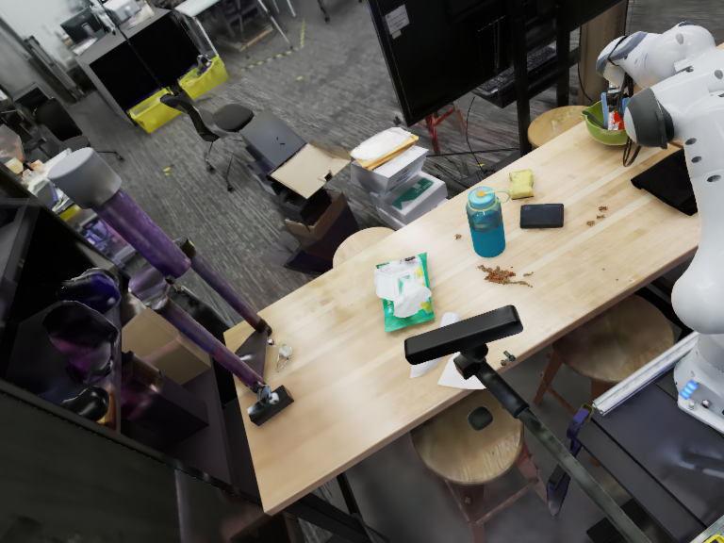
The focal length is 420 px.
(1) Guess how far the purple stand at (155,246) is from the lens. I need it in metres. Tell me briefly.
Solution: About 0.85 metres from the camera.
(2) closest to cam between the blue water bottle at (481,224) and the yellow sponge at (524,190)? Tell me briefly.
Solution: Should be the blue water bottle.
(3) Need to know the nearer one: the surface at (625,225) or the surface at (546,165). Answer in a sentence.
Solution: That would be the surface at (625,225).
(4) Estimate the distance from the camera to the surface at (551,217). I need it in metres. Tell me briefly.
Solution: Maybe 1.22 metres.
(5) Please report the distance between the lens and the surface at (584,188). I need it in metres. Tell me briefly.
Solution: 1.27 metres.
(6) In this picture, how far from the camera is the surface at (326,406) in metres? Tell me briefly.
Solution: Roughly 1.09 metres from the viewpoint.
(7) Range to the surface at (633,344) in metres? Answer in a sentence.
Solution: The depth is 1.25 metres.
